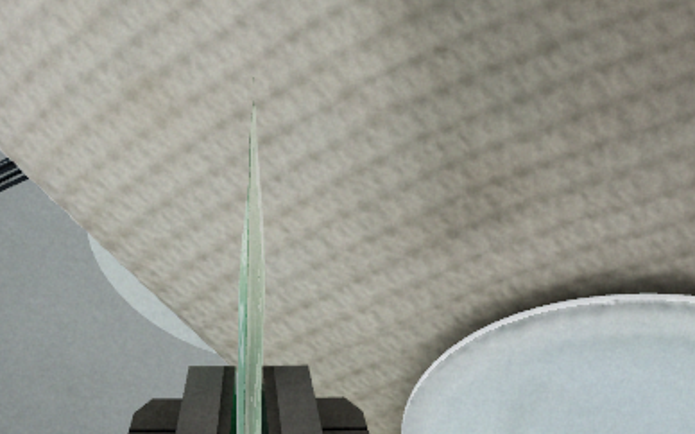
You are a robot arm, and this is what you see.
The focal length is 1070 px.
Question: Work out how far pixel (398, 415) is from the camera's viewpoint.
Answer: ~378mm

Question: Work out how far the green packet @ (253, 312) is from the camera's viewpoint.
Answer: ~157mm

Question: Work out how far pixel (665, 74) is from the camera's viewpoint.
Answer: ~263mm

